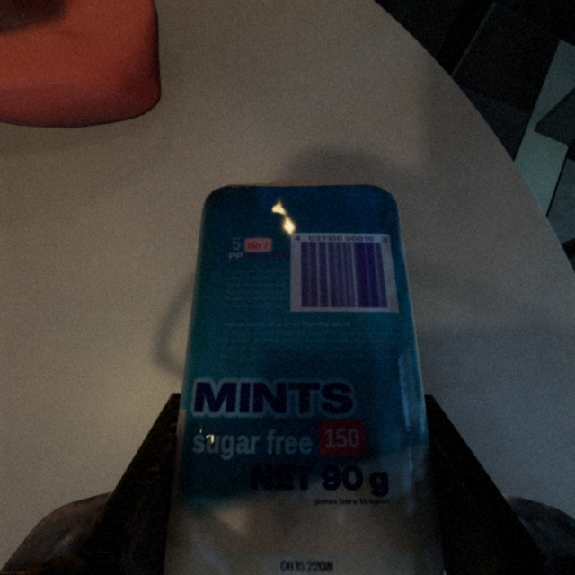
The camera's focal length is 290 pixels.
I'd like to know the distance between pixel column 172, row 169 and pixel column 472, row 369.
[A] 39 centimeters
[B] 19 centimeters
[B]
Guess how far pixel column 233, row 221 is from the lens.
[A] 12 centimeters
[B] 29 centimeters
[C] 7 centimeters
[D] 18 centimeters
[C]
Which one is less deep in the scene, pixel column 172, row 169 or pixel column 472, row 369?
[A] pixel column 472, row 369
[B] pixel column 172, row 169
[A]
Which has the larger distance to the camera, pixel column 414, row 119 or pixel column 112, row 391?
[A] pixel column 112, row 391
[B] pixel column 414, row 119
[B]
